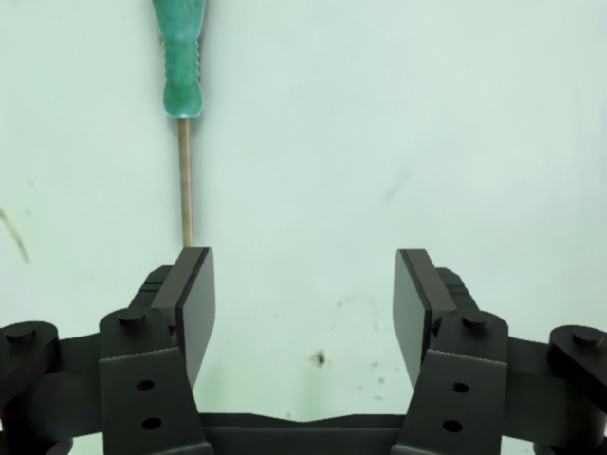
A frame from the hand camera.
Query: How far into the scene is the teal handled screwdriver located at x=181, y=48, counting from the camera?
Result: 27.6cm.
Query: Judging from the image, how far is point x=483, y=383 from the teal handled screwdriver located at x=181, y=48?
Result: 22.9cm.
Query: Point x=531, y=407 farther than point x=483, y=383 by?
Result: 2.3cm.
